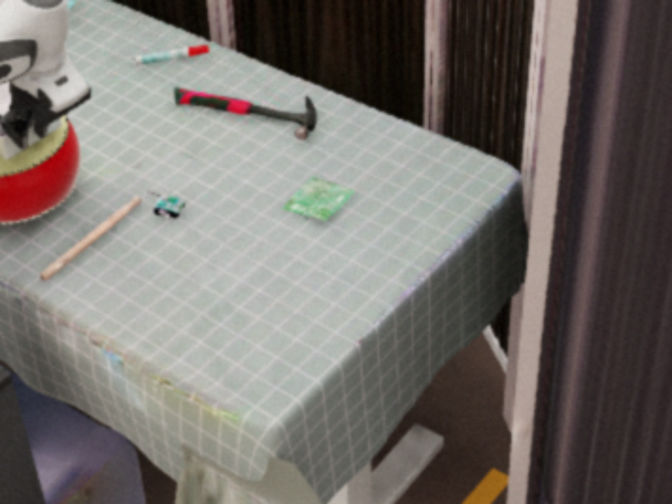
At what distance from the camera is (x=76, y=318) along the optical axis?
7.196 ft

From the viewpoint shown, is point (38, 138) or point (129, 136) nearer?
point (38, 138)

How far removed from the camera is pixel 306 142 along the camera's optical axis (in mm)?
2491

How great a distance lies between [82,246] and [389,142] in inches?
22.46

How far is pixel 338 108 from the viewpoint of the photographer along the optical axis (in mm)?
2558

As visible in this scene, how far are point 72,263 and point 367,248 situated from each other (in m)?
0.48

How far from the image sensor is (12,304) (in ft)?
7.48

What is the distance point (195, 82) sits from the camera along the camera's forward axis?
8.627 ft

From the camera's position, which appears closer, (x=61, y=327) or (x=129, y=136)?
(x=61, y=327)

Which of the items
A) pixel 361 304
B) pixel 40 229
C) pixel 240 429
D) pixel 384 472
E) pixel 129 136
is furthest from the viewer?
pixel 384 472

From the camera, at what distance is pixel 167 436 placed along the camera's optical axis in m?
2.19

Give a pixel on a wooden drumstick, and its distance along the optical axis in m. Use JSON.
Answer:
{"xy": [44, 274], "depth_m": 2.244}

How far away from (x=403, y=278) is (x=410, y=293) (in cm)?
3.0

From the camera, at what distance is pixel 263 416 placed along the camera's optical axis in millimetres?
2040

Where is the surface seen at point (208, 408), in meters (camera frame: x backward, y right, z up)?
(-2.074, -0.186, -0.229)

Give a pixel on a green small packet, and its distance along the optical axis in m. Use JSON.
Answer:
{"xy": [314, 189], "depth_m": 2.387}

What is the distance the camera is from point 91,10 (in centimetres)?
281.7

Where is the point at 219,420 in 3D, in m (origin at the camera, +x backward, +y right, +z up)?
(-2.068, -0.169, -0.245)

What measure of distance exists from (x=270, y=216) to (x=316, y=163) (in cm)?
15.2
